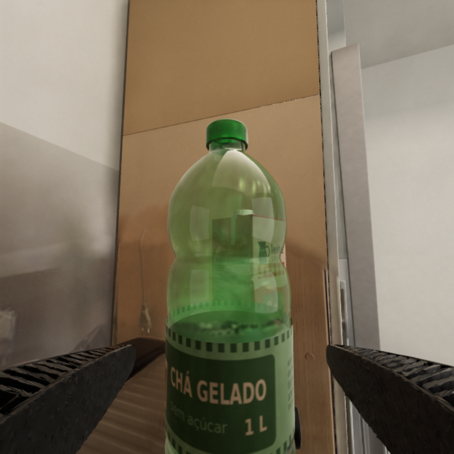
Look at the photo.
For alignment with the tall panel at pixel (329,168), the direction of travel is right.
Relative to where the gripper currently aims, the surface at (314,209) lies 0.142 metres right and 0.123 metres up.
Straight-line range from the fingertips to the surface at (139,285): 0.383 metres.
